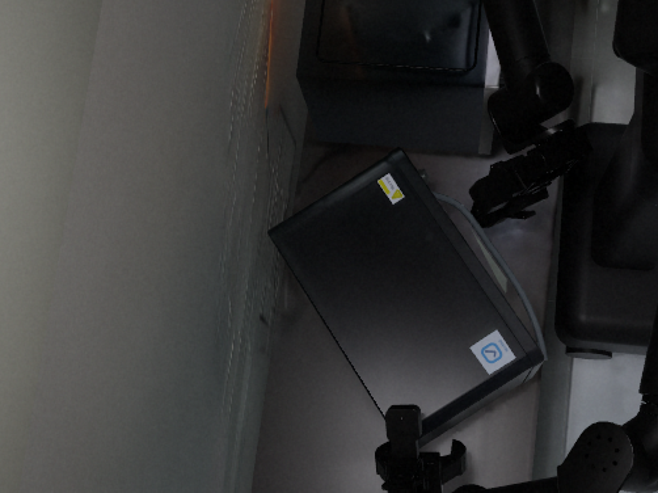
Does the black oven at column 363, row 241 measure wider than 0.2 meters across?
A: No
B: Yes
B: Yes
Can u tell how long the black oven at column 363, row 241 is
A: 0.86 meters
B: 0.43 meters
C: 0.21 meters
B: 0.43 meters
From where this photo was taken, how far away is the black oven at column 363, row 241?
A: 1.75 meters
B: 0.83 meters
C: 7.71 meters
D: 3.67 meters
A: 1.75 meters
